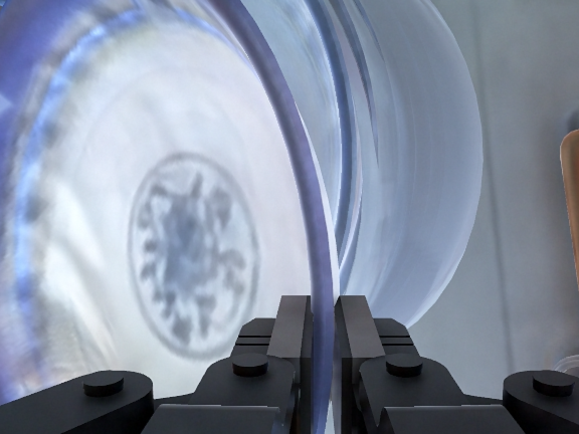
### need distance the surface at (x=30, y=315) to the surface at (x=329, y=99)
Somewhere around 13.2 cm.

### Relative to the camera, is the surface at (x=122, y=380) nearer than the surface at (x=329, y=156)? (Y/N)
Y

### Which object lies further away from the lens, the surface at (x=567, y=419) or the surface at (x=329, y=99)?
The surface at (x=329, y=99) lies farther out.

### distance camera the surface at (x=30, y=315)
Depth: 23.3 cm.

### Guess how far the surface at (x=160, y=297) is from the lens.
It's about 20.9 cm away.

